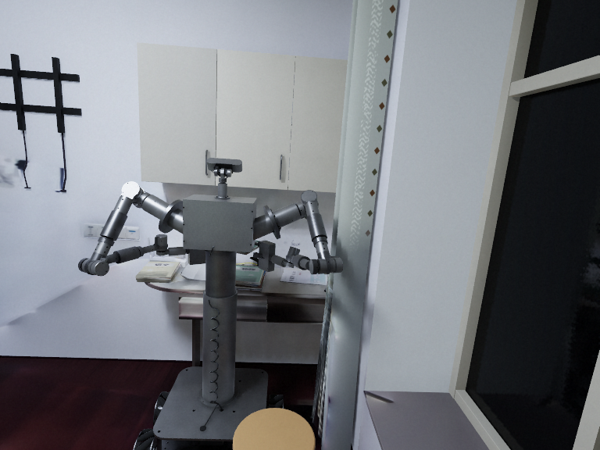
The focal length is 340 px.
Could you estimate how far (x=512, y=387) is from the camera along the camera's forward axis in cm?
125.6

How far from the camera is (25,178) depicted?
2084 mm

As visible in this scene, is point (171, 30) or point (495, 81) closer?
point (495, 81)

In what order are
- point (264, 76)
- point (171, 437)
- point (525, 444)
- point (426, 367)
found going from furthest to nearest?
point (264, 76), point (426, 367), point (171, 437), point (525, 444)

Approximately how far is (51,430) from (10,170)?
59.95 inches

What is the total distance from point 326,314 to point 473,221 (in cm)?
84.4

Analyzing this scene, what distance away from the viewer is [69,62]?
1976 millimetres

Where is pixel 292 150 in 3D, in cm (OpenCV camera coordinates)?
(-4.1, -40.8, 184.4)

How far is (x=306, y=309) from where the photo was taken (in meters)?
1.90

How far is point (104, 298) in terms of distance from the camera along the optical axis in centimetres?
227.7

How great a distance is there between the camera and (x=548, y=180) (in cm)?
113.9

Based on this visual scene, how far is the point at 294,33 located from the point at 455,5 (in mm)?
1011

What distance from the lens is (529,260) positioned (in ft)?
3.96

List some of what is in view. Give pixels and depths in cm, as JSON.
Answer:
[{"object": "wall cupboard door", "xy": [261, 104], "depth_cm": 178.7}, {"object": "cream textbook", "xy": [169, 269], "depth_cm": 198.2}]

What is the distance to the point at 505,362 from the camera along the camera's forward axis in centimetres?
130.6

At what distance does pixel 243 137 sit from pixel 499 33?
1222 mm

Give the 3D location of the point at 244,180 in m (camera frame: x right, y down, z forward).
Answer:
(-0.305, -0.244, 1.866)

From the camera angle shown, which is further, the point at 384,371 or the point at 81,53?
the point at 81,53
